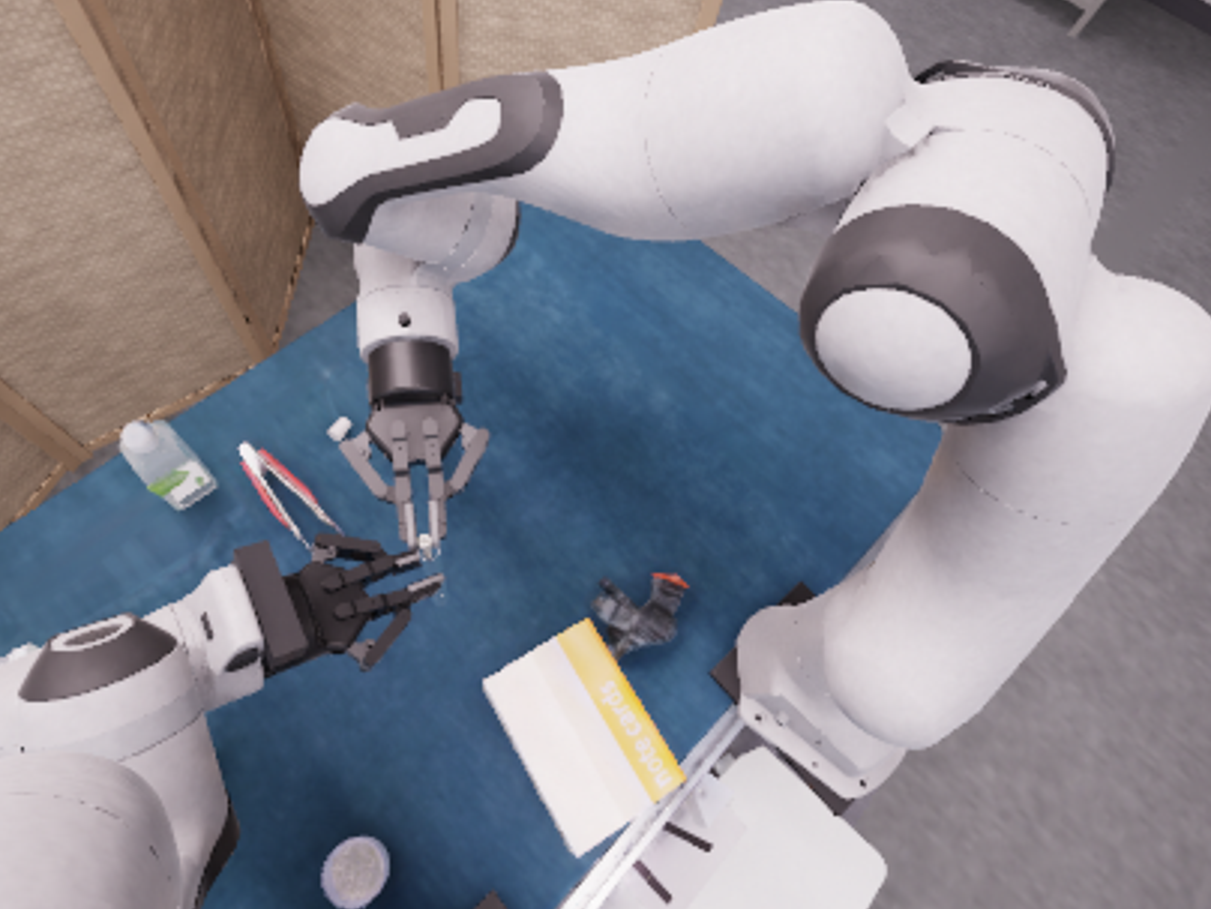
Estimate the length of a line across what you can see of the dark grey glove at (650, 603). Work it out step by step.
True size ≈ 10.3 cm
Edges: (605, 620), (682, 593)
Size in the image = √((682 - 605)² + (620 - 593)²) = 82 px
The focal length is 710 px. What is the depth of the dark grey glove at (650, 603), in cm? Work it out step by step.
Depth = focal length · true size / size in the image = 710 · 10.3 / 82 = 89.2 cm
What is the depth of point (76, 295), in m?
1.283
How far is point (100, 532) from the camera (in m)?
0.857
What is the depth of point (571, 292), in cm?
107.3
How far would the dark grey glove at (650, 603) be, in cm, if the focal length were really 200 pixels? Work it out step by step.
Depth = focal length · true size / size in the image = 200 · 10.3 / 82 = 25.1 cm
